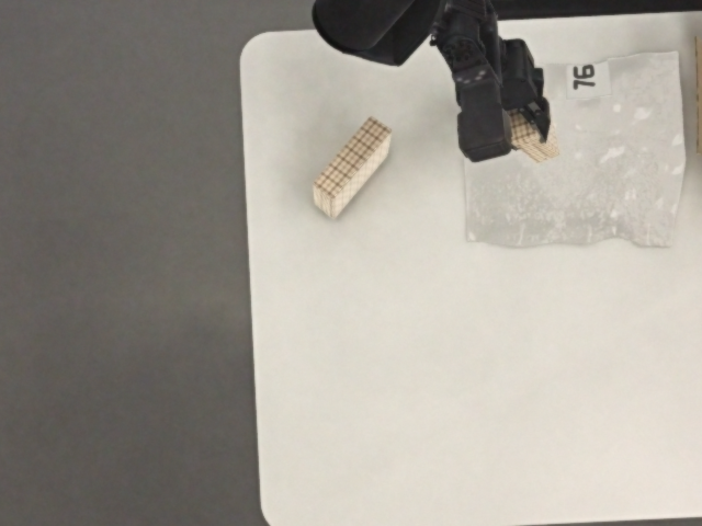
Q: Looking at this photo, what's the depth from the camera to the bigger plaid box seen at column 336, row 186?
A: 6.7 feet
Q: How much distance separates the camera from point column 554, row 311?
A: 7.0 feet
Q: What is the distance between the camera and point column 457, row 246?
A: 7.0 feet
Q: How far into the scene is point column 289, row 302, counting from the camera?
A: 7.0 feet
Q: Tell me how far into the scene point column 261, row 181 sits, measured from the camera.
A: 7.1 feet
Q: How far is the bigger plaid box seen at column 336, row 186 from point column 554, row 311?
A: 1.0 feet
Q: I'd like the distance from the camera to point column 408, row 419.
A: 6.9 feet
